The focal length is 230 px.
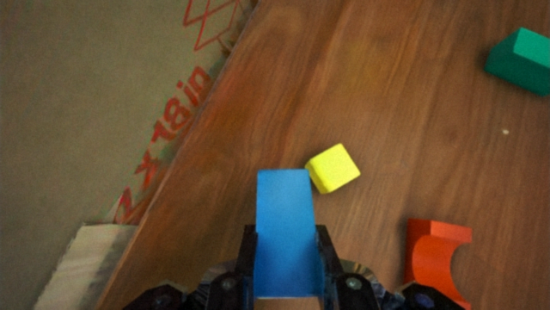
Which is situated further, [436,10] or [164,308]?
[436,10]

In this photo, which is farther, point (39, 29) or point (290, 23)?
point (290, 23)

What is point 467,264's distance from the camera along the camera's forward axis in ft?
0.618

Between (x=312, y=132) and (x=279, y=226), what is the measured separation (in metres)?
0.119

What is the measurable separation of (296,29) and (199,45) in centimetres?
9.7

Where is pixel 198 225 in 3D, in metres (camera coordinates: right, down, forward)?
(-0.064, 0.058, 0.193)

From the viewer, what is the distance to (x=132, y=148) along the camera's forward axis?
18.6 cm

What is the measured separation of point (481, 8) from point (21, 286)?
1.488ft

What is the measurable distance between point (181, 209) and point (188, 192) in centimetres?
1.5

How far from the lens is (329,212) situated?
0.196 metres

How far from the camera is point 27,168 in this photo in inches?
5.13

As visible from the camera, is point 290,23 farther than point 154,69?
Yes

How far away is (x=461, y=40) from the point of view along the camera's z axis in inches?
9.14

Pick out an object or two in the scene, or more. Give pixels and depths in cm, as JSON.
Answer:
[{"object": "small yellow block", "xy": [329, 174], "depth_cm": 17.2}, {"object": "blue rectangular block", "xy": [279, 249], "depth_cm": 10.4}, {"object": "green rectangular block", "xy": [531, 53], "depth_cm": 19.6}]

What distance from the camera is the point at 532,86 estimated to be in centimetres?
21.5

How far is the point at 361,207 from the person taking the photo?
7.76 inches

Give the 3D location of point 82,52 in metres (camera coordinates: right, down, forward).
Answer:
(-0.112, -0.060, 0.135)

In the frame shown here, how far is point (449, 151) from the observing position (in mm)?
208
